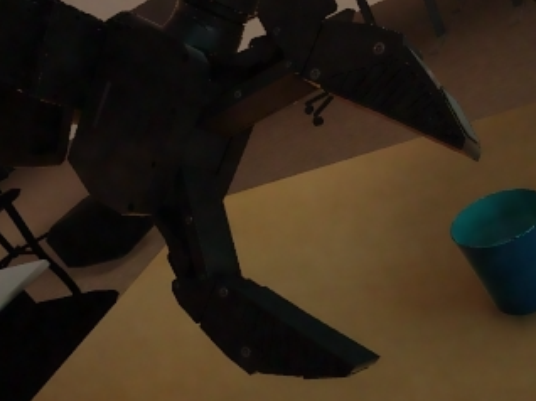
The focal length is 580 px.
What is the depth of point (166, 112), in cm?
24.7
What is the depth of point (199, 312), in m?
0.260
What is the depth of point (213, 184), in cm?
28.0
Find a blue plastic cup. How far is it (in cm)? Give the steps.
Position in the image: (511, 223)
Opposite edges: (495, 192), (512, 315)
Apparent size = √((512 - 495)² + (315 - 192)²) = 124 px
Physical size ≈ 10.3 cm
Distance from the camera = focal length × physical size / apparent size = 580 × 10.3 / 124 = 48.2 cm
